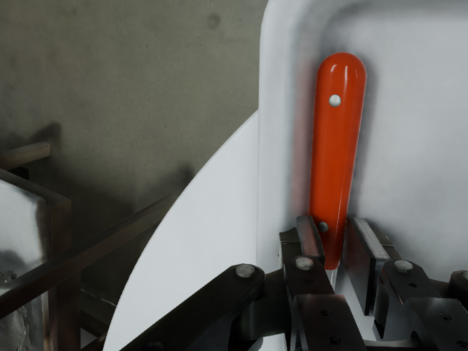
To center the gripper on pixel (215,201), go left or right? Pretty sure it's left.
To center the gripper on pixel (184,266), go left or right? Pretty sure it's left.
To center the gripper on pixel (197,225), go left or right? Pretty sure it's left.
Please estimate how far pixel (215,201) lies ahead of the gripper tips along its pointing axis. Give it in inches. Roughly 1.5 in.
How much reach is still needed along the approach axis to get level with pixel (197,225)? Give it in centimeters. About 4.2 cm along the axis.
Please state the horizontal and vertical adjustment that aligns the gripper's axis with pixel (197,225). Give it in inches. Go 2.3 in left and 0.5 in down.
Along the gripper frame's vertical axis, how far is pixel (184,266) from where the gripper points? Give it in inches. Shift 1.6 in down.
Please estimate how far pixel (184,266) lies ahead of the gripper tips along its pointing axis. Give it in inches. 1.8 in in the pointing direction.
